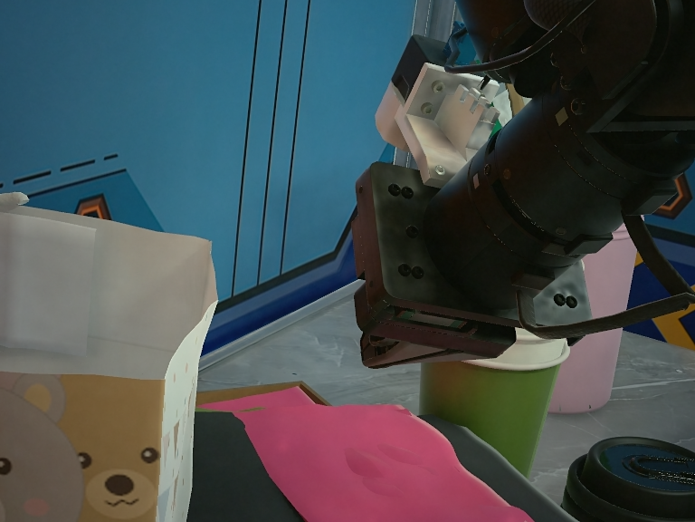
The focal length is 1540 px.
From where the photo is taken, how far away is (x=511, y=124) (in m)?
0.585

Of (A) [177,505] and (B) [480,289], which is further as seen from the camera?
(B) [480,289]

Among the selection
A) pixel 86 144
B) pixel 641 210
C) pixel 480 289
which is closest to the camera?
pixel 641 210

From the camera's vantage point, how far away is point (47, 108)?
921mm

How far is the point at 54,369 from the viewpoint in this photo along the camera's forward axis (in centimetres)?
49.0

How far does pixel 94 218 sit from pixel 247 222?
0.700 metres

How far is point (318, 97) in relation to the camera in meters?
1.227

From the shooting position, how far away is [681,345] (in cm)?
132.2

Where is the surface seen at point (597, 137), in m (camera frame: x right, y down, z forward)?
(0.088, -0.043, 0.542)

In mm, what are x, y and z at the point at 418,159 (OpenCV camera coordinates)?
(30, -43, 647)

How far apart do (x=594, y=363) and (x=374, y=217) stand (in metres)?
0.484

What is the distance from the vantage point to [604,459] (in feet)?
2.814

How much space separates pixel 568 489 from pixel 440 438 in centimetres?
8.2

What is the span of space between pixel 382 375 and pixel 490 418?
0.243 meters

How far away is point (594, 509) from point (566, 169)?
32.7 cm

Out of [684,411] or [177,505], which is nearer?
[177,505]

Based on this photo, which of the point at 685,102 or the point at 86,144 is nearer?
the point at 685,102

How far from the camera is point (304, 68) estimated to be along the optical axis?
1.195 meters

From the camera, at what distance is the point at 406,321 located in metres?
0.618

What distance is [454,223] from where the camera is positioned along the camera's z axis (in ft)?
1.991

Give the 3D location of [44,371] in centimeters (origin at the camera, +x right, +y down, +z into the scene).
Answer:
(-9.6, 3.5, 49.0)

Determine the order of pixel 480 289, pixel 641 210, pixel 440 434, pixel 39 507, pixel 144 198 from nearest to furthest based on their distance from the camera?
pixel 39 507
pixel 641 210
pixel 480 289
pixel 440 434
pixel 144 198

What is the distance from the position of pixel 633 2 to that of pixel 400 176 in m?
0.167
